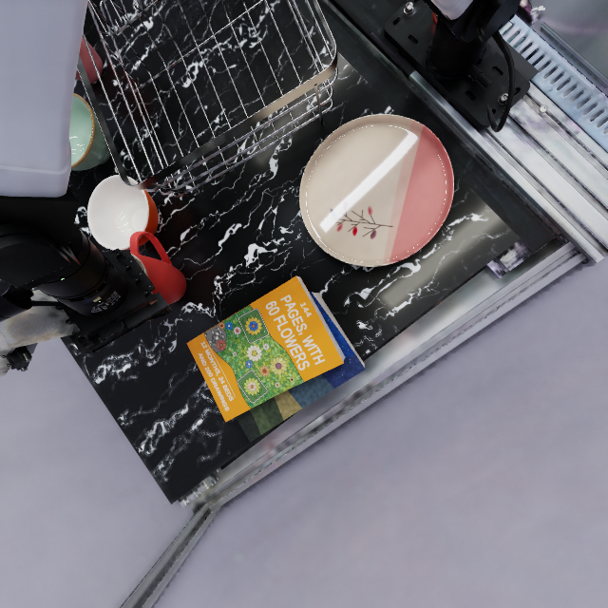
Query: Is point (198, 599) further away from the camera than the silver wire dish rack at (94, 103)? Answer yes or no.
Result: No
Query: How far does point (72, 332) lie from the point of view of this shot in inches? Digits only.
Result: 11.7
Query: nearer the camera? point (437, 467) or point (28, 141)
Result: point (28, 141)
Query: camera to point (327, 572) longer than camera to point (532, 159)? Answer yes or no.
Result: No
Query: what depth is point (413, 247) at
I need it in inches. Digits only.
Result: 15.2
